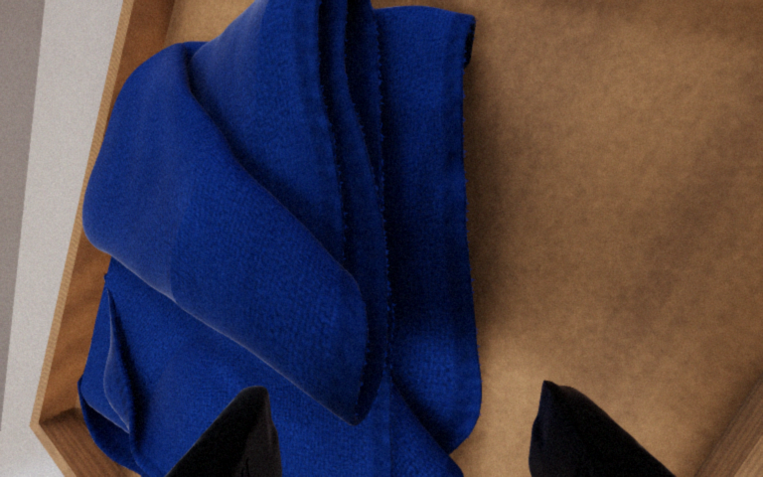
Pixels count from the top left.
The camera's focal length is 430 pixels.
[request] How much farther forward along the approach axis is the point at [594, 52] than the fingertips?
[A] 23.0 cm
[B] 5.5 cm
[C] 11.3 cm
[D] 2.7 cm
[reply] [B] 5.5 cm
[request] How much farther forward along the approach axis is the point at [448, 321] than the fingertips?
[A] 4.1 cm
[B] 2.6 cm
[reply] [A] 4.1 cm
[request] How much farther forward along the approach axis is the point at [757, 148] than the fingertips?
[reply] 3.1 cm
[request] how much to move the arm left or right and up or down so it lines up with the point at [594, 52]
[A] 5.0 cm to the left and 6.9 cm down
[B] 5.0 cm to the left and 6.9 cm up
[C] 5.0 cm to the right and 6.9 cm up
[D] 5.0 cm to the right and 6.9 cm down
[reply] [C] 5.0 cm to the right and 6.9 cm up
